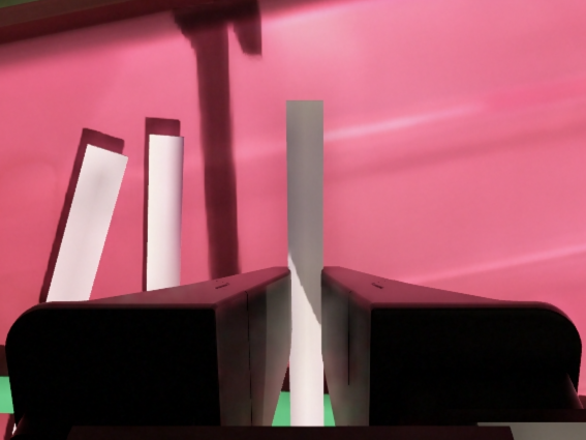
Query: Along the gripper's pointing direction, would the white strip @ (91, 222) lie beyond a 0.04 m advance? (yes/no)
Result: no
Query: Should the hand be moved left or right to match up with the white strip @ (91, 222)?
Result: left
